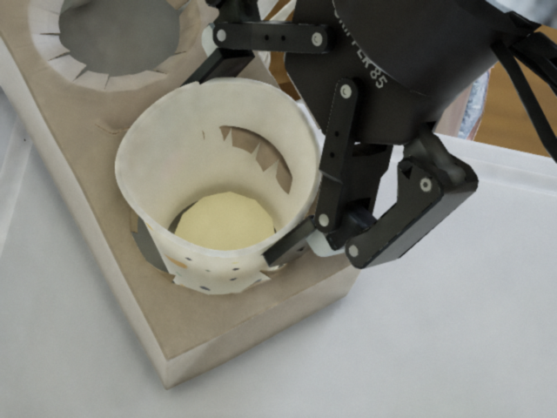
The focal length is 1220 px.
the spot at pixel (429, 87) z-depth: 46.7 cm.
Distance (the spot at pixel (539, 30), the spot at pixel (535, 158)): 118.1 cm.
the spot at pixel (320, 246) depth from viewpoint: 52.3 cm.
